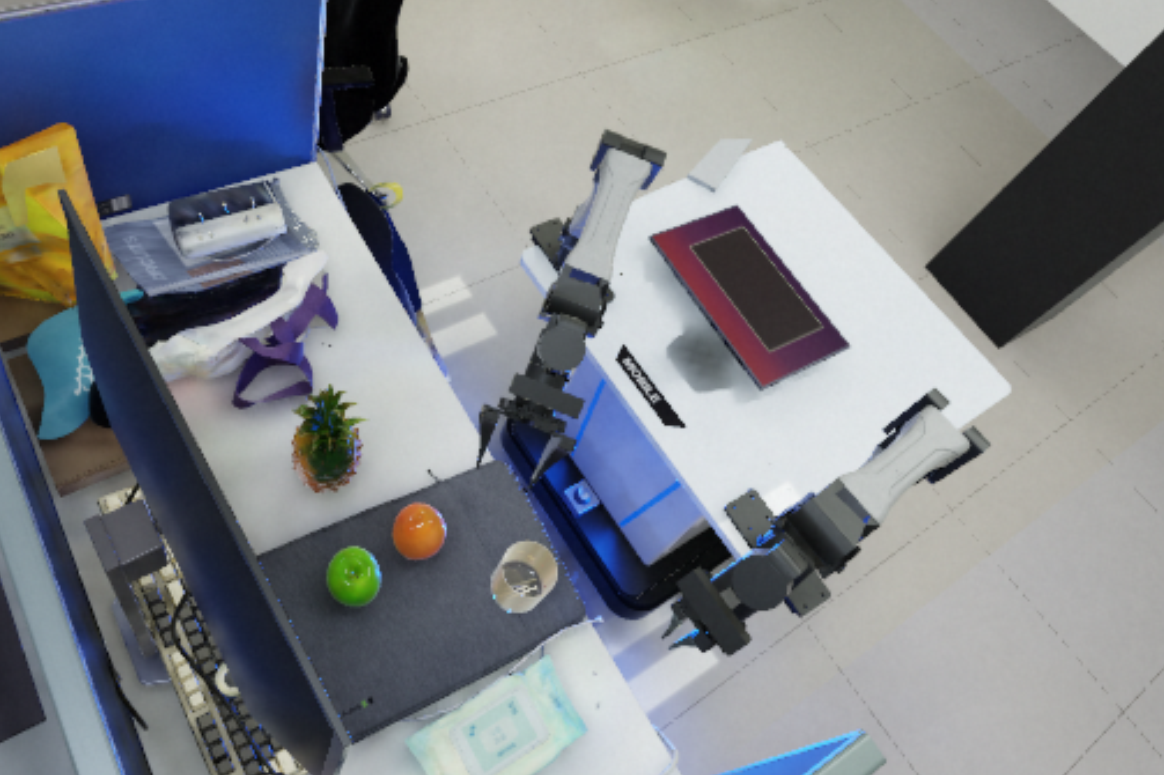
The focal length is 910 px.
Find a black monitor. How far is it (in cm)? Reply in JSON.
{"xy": [258, 676], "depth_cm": 79.8}
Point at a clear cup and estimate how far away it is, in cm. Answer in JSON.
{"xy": [526, 567], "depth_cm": 133.3}
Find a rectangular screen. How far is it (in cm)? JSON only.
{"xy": [750, 308], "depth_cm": 165.8}
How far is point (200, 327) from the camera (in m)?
1.384
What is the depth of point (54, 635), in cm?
77.4
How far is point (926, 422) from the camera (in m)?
1.073
